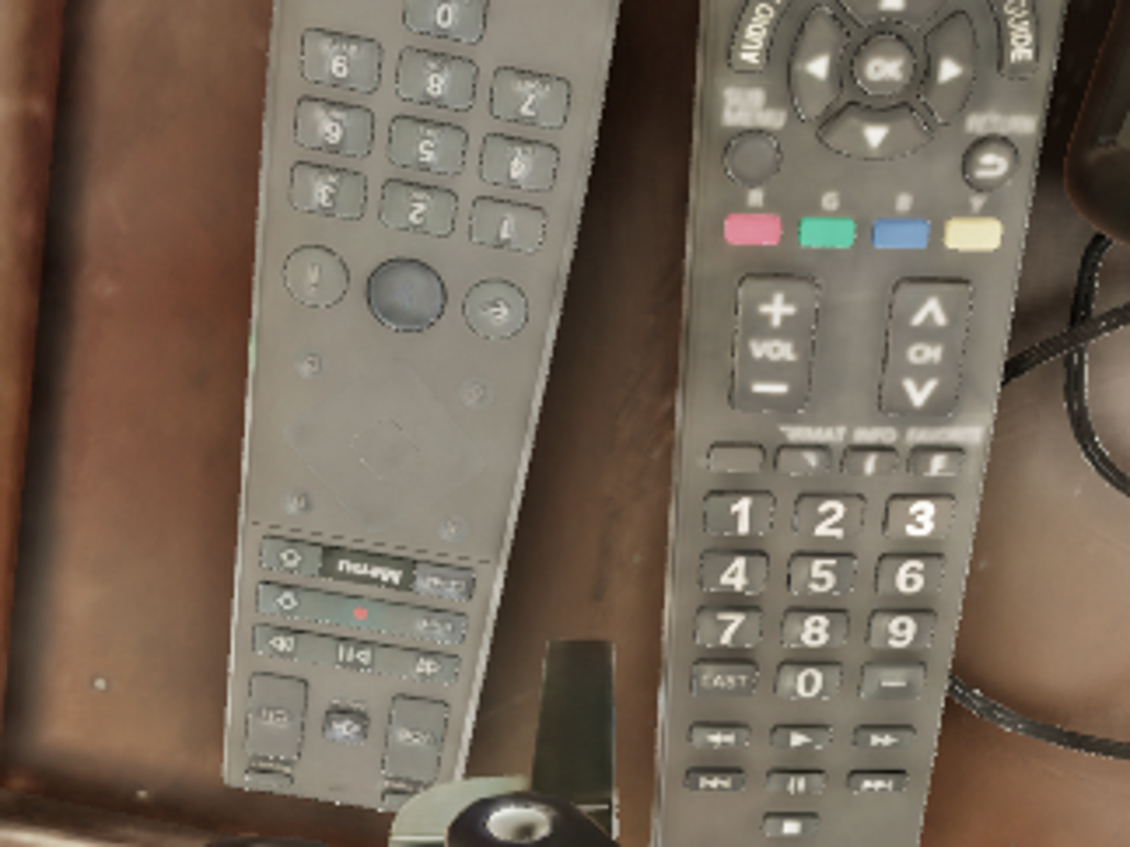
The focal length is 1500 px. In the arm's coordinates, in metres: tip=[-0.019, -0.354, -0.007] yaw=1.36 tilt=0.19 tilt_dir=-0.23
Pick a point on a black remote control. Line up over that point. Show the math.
Black remote control: at (872, 446)
Going straight down, the gripper lands at: (821, 408)
Error right in the picture ≈ 0.008 m
Error up in the picture ≈ -0.007 m
Picture right, in the arm's axes = (cos(yaw), sin(yaw)) = (cos(1.36), sin(1.36)) = (0.209, 0.978)
Picture up, in the arm's axes = (-sin(yaw), cos(yaw)) = (-0.978, 0.209)
Move = error right × picture right + error up × picture up = 0.008 × (0.209, 0.978) + (-0.007) × (-0.978, 0.209) = (0.009, 0.006) m
Target = tip + move = (-0.019, -0.354) + (0.009, 0.006) = (-0.010, -0.348) m
Distance to move = √(0.009² + 0.006²) = 0.011 m
Lined up already (within 0.02 m)? 0.011 < 0.02, so yes
